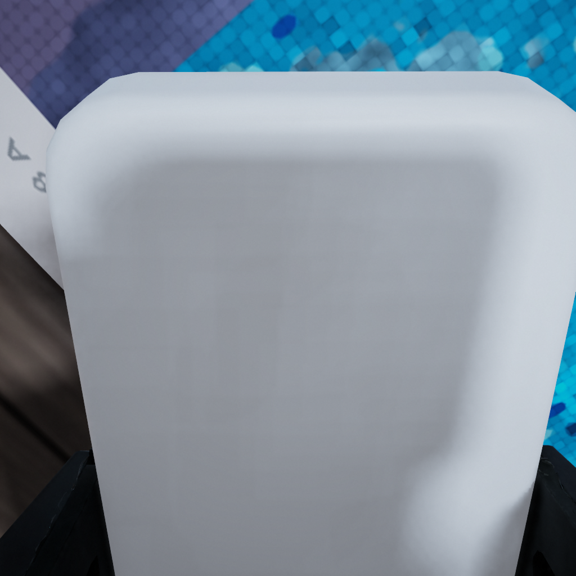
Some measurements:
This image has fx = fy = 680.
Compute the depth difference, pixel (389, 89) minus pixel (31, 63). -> -5.8 cm
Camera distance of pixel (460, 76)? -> 7.5 cm
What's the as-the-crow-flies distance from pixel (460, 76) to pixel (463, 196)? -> 1.4 cm
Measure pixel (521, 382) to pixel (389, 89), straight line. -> 3.8 cm
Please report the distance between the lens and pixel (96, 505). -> 9.0 cm
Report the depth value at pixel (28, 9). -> 12.3 cm
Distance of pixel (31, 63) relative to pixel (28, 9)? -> 0.9 cm
